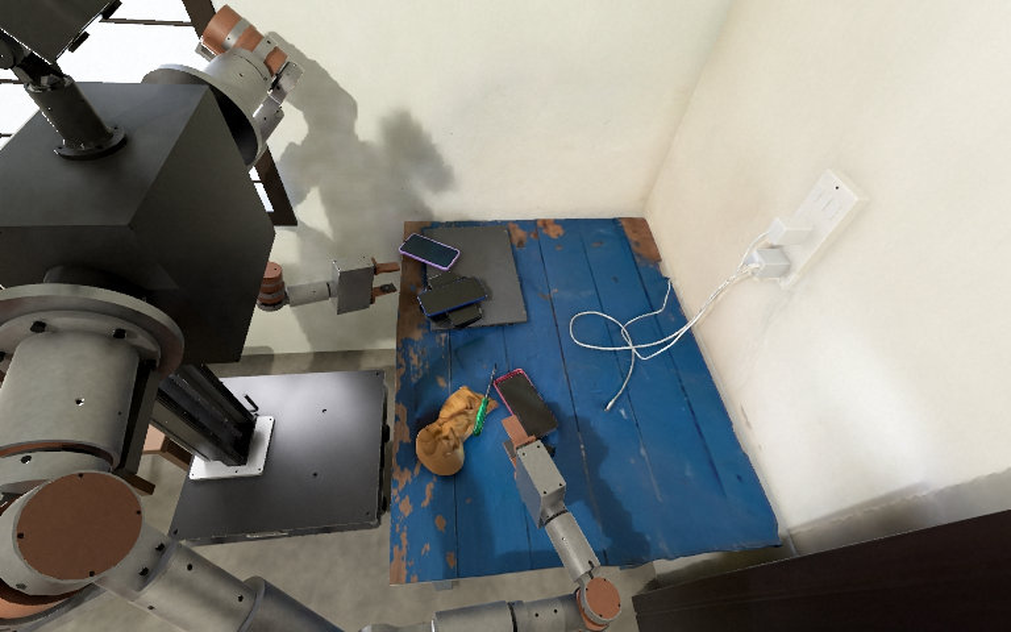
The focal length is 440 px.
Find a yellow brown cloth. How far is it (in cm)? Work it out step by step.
Location: (441, 456)
Opposite edges: (432, 472), (461, 387)
Apparent span = sqrt((461 - 432)**2 + (472 - 387)**2) = 90 px
True span ~ 19.7 cm
Distance from the camera = focal length * true span / apparent span = 440 * 19.7 / 90 = 96.3 cm
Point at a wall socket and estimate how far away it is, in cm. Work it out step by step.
Location: (824, 224)
Opposite edges: (794, 213), (830, 244)
Apparent span = sqrt((830 - 794)**2 + (244 - 213)**2) = 48 px
True span ~ 9.0 cm
Distance from the camera = focal length * true span / apparent span = 440 * 9.0 / 48 = 82.5 cm
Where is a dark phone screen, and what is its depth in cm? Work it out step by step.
Location: (532, 410)
Opposite edges: (508, 377), (546, 434)
Apparent span = sqrt((546 - 508)**2 + (434 - 377)**2) = 69 px
True span ~ 16.0 cm
Distance from the camera = focal length * true span / apparent span = 440 * 16.0 / 69 = 102.0 cm
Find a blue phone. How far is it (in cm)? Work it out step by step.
Location: (474, 287)
Opposite edges: (421, 306), (483, 286)
Apparent span = sqrt((483 - 421)**2 + (306 - 286)**2) = 65 px
True span ~ 16.6 cm
Distance from the camera = focal length * true span / apparent span = 440 * 16.6 / 65 = 112.4 cm
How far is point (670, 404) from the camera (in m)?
1.04
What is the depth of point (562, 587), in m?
1.46
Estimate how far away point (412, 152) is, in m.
1.19
